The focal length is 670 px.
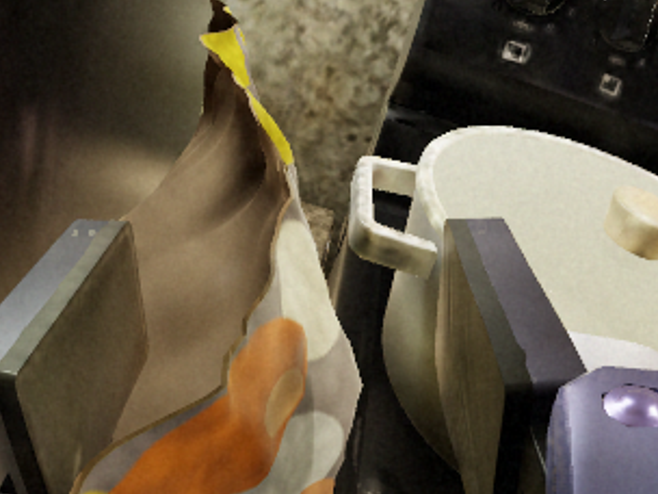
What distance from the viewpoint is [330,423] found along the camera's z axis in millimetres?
99

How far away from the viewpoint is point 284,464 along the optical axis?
0.09m

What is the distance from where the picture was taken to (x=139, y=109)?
1.228ft

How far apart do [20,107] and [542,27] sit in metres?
0.34

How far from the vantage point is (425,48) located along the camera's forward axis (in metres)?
0.43

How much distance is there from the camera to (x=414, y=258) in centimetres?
29.5

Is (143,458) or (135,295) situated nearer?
(143,458)

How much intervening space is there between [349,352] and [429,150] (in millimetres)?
257

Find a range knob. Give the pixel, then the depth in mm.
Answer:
(617, 9), 403 mm

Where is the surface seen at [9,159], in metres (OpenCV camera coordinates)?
(-0.118, -0.030, 0.228)

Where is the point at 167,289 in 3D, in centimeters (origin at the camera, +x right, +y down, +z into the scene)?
(-3.4, 0.9, 14.1)

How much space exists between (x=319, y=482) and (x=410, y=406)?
235 millimetres

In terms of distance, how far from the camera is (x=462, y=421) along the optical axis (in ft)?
0.22

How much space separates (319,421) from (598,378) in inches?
2.26

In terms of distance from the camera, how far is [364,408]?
1.181 ft

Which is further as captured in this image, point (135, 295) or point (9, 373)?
point (135, 295)

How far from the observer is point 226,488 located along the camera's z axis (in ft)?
0.24
